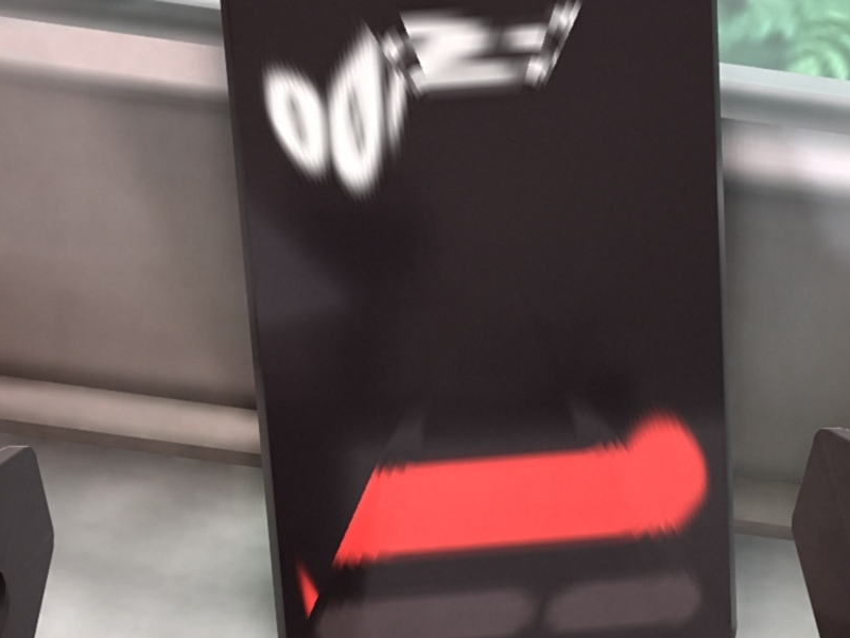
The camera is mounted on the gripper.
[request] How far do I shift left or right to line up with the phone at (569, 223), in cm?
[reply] Right 2.3 centimeters
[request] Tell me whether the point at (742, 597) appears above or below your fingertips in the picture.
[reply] Below
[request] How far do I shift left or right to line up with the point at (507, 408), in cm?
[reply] Right 1.4 centimeters
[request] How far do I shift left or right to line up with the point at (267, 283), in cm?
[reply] Left 2.1 centimeters
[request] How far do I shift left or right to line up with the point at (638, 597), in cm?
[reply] Right 3.5 centimeters
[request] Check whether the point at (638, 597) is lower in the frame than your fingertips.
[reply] Yes
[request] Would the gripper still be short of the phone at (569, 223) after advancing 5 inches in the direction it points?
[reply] No
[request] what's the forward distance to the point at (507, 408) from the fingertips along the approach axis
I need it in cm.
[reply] Approximately 3.5 centimeters
